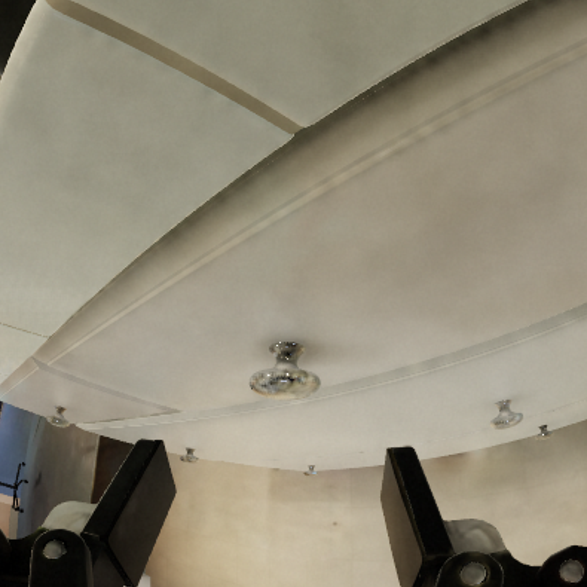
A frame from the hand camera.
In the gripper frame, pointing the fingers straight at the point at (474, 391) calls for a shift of 5 inches to the right and 3 inches down.
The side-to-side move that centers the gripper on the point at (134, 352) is 3 inches to the left.
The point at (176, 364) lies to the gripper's left.
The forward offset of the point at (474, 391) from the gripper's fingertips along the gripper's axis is 6 inches.
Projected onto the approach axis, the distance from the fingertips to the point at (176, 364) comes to 4 inches.
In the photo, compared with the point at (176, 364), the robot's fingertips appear lower.
